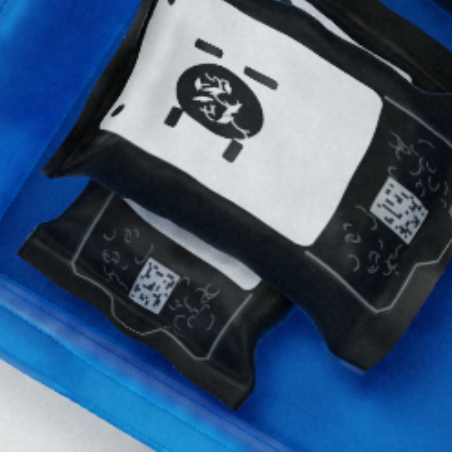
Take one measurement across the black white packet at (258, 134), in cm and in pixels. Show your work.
True span: about 11.5 cm
Edges: (120, 45), (451, 258)
Apparent span = sqrt((451 - 120)^2 + (258 - 45)^2) = 394 px
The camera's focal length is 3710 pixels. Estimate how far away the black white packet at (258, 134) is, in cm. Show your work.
Depth = focal length * true span / apparent span = 3710 * 11.5 / 394 = 108.3 cm
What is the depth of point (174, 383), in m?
1.103
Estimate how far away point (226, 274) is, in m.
1.094
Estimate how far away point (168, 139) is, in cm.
106.6
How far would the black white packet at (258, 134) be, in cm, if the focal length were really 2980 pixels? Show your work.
Depth = focal length * true span / apparent span = 2980 * 11.5 / 394 = 87.0 cm
